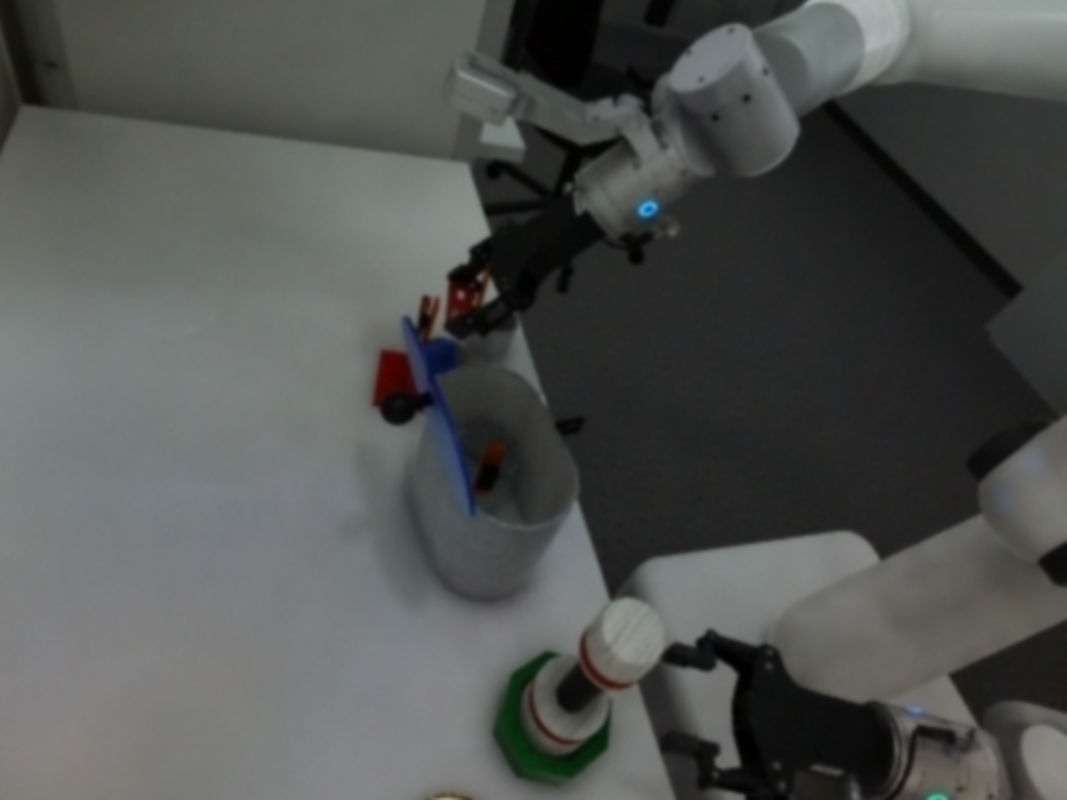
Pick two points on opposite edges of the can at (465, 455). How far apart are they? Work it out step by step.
Actual size ≈ 15.3 cm
Edge pixels: (422, 537), (510, 370)
Size in the image = √((510 - 422)² + (537 - 370)²) = 189 px
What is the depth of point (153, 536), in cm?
47.1
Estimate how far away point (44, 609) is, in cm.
42.1
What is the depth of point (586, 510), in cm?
150.9
